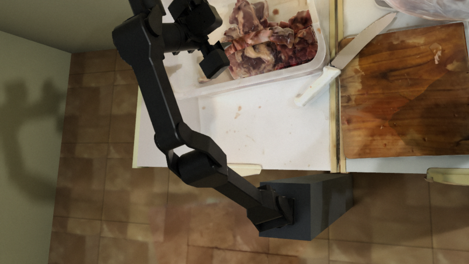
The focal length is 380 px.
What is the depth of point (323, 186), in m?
1.120
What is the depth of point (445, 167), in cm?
86.9
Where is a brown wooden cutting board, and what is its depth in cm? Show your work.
Pixel: (382, 120)
Edges: (420, 27), (425, 156)
Size in the image = sqrt((425 - 420)^2 + (156 - 27)^2) = 129 px
Real size ≈ 30.6 cm
Distance from the camera = focal length * real size / size in the image = 380 * 30.6 / 129 = 90.1 cm
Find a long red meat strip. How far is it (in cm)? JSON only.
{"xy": [267, 35], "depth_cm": 99.0}
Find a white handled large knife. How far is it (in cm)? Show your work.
Pixel: (377, 28)
Edges: (296, 105), (391, 13)
Size in the image = sqrt((391 - 296)^2 + (105 - 13)^2) = 132 px
Real size ≈ 33.2 cm
Distance from the camera = focal length * real size / size in the image = 380 * 33.2 / 132 = 95.6 cm
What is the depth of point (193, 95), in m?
0.962
